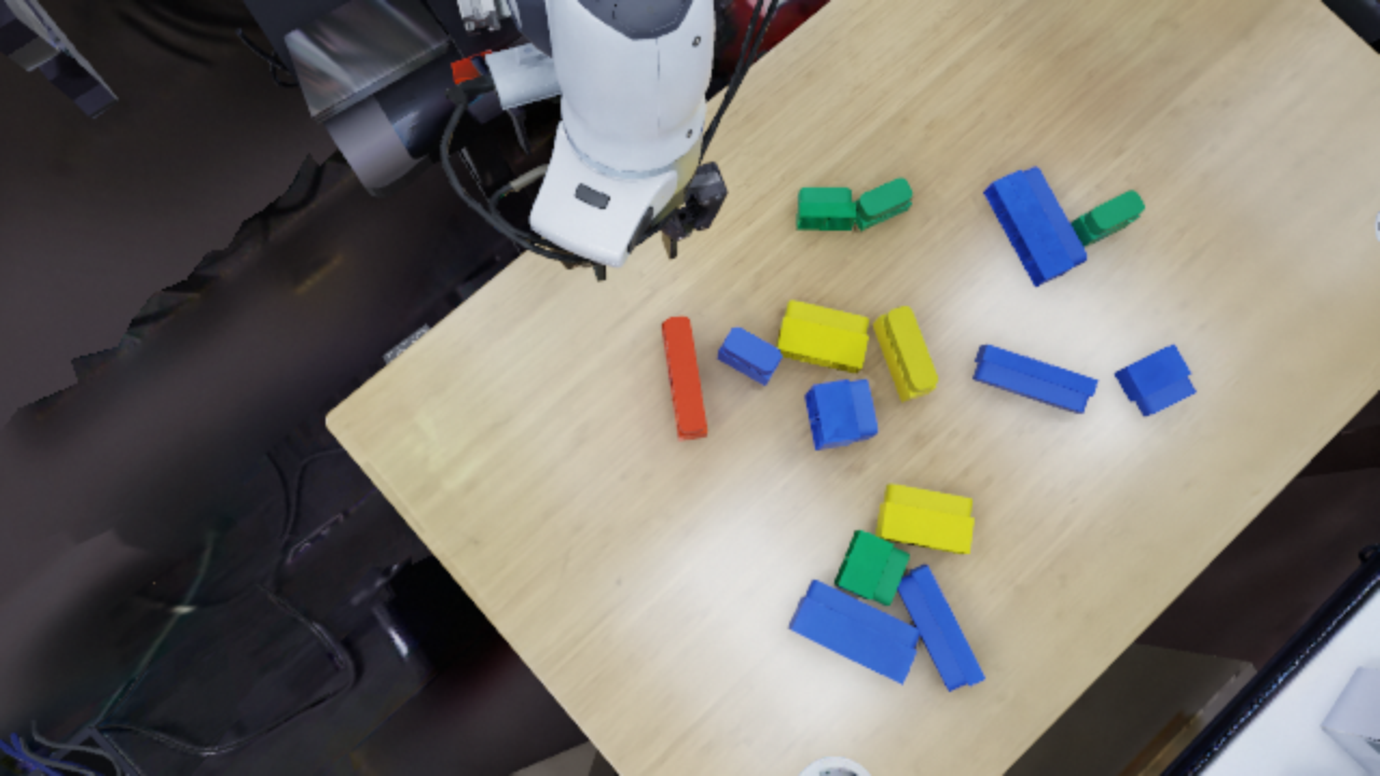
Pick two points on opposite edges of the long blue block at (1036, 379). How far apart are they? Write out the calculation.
Real size ≈ 12.7 cm
Endpoints: (974, 359), (1088, 397)
Size in the image = sqrt((1088 - 974)^2 + (397 - 359)^2) = 120 px
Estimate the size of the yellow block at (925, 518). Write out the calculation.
Real size ≈ 9.8 cm
Endpoints: (879, 510), (972, 527)
Size in the image = sqrt((972 - 879)^2 + (527 - 510)^2) = 95 px
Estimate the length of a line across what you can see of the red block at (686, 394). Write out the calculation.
Real size ≈ 13.1 cm
Endpoints: (674, 317), (693, 439)
Size in the image = sqrt((693 - 674)^2 + (439 - 317)^2) = 123 px
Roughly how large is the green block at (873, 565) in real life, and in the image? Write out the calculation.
Real size ≈ 6.3 cm
Endpoints: (860, 597), (884, 540)
Size in the image = sqrt((884 - 860)^2 + (597 - 540)^2) = 62 px
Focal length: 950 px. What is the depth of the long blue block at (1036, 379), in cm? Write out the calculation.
Distance from the camera = focal length * real size / size in the image = 950 * 12.7 / 120 = 100.5 cm
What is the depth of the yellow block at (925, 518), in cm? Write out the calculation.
Distance from the camera = focal length * real size / size in the image = 950 * 9.8 / 95 = 98.0 cm
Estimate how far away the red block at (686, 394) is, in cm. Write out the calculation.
Distance from the camera = focal length * real size / size in the image = 950 * 13.1 / 123 = 101.2 cm
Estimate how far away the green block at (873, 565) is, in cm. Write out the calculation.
Distance from the camera = focal length * real size / size in the image = 950 * 6.3 / 62 = 96.5 cm
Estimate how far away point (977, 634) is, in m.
1.013
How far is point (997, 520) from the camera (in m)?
1.036
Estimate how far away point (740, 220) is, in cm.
109.0
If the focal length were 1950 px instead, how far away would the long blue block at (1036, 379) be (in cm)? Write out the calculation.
Distance from the camera = focal length * real size / size in the image = 1950 * 12.7 / 120 = 206.4 cm
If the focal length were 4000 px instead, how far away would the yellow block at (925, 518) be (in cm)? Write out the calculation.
Distance from the camera = focal length * real size / size in the image = 4000 * 9.8 / 95 = 412.6 cm
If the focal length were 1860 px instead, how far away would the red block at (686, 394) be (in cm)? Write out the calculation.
Distance from the camera = focal length * real size / size in the image = 1860 * 13.1 / 123 = 198.1 cm
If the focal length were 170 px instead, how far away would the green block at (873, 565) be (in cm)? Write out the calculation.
Distance from the camera = focal length * real size / size in the image = 170 * 6.3 / 62 = 17.3 cm
